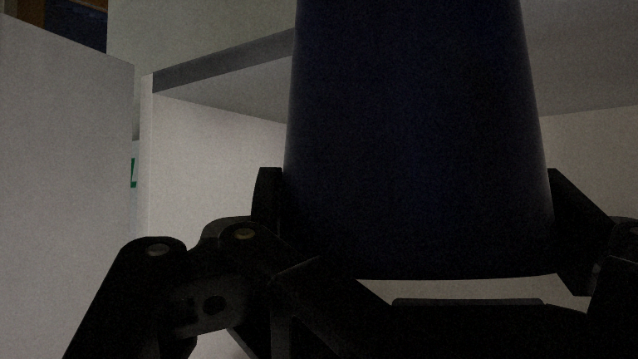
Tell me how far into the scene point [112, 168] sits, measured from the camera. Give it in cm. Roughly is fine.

roughly 38 cm

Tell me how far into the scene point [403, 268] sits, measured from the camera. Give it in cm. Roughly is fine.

roughly 11 cm

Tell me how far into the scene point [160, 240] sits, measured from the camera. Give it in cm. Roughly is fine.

roughly 11 cm

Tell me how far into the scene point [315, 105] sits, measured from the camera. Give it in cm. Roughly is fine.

roughly 13 cm

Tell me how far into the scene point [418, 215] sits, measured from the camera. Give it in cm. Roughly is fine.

roughly 11 cm

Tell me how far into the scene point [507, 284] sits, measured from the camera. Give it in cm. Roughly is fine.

roughly 51 cm

